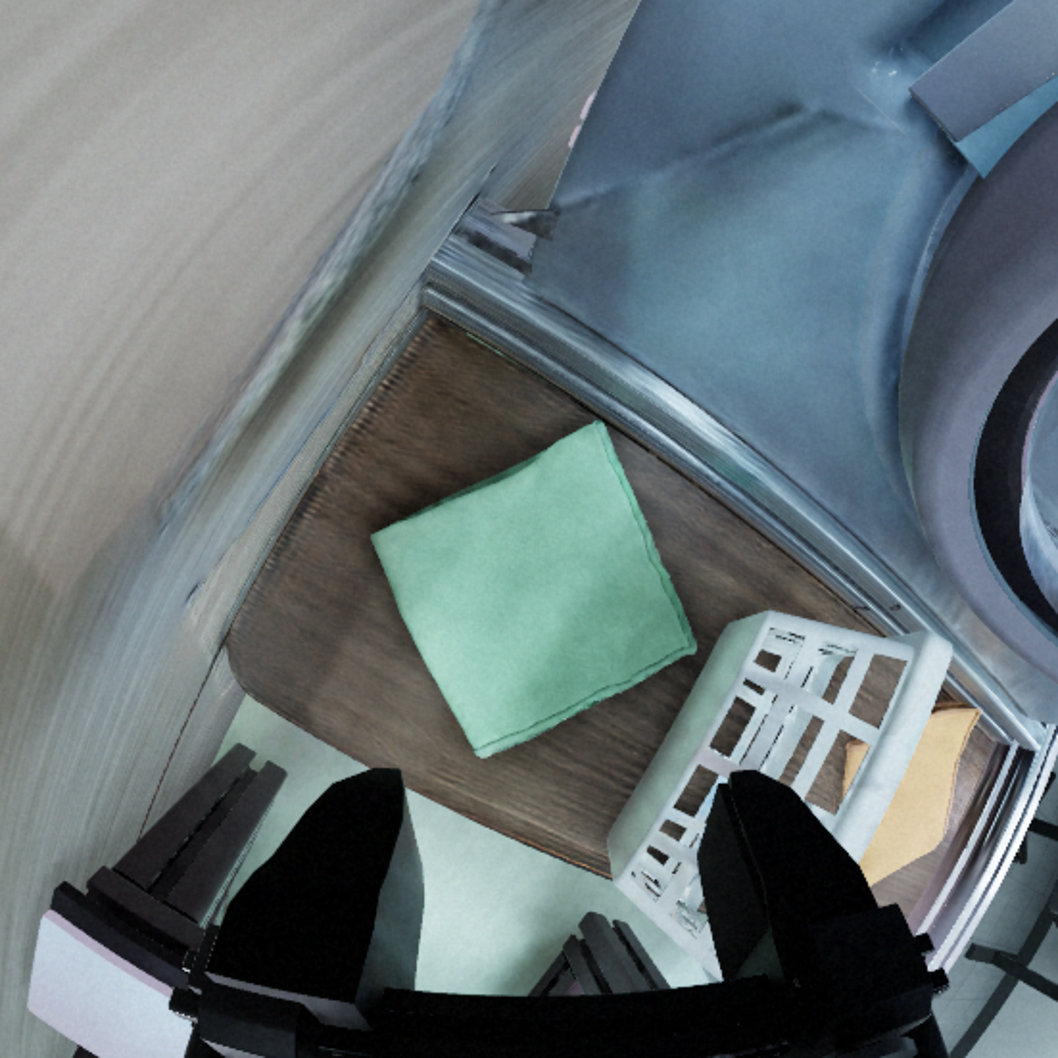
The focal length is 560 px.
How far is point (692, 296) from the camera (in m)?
0.140
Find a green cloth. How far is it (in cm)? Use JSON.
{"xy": [492, 621], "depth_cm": 21.2}
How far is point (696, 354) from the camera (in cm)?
16.5
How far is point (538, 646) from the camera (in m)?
0.217
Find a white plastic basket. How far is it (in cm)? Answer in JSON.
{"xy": [719, 682], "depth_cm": 19.3}
